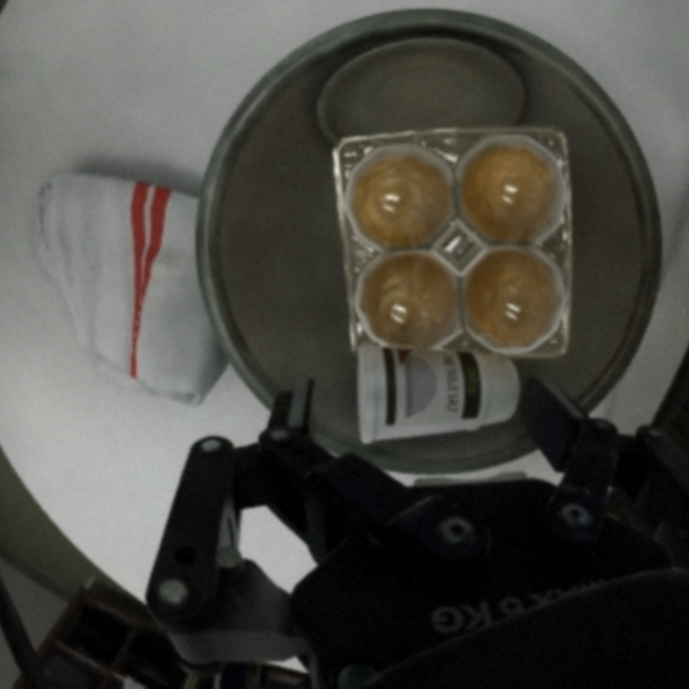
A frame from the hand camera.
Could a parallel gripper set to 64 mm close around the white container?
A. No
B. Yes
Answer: B
